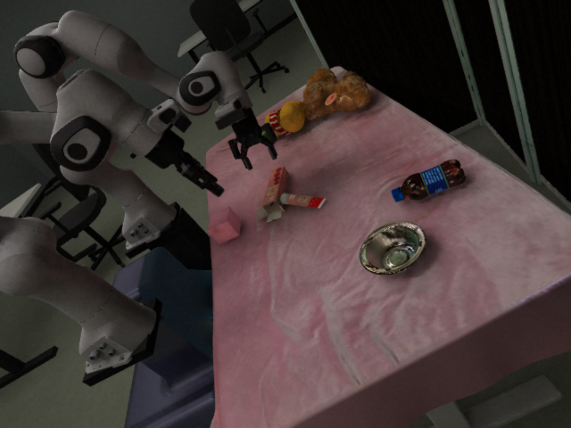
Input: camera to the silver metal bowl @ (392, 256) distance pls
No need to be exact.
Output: 0.79 metres
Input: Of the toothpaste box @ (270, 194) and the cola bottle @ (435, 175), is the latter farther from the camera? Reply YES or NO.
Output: NO
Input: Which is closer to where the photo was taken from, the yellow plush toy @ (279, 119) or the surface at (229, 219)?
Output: The surface at (229, 219)
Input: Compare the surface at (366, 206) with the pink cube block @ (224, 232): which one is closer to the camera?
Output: The surface at (366, 206)
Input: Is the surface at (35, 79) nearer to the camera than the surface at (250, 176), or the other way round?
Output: The surface at (35, 79)
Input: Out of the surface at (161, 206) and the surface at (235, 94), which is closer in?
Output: The surface at (235, 94)
